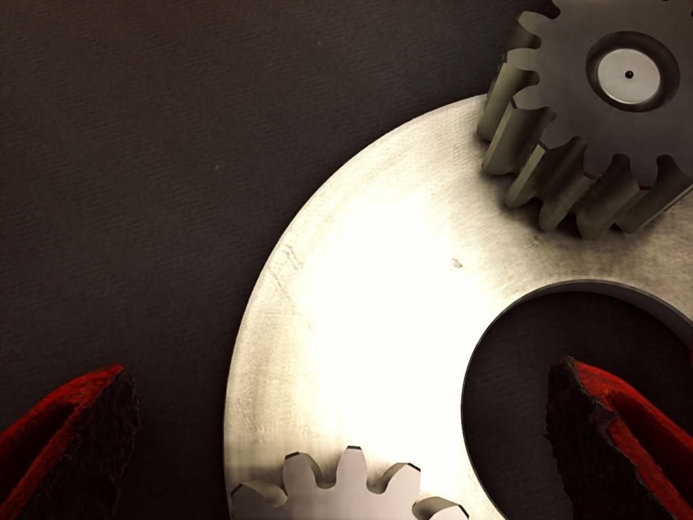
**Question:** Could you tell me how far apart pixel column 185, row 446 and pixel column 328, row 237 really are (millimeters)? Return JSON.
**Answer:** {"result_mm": 48}

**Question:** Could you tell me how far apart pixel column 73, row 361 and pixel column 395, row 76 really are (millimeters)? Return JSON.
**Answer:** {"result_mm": 92}

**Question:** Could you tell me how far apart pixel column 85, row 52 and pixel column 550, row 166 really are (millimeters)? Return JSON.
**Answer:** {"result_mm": 107}

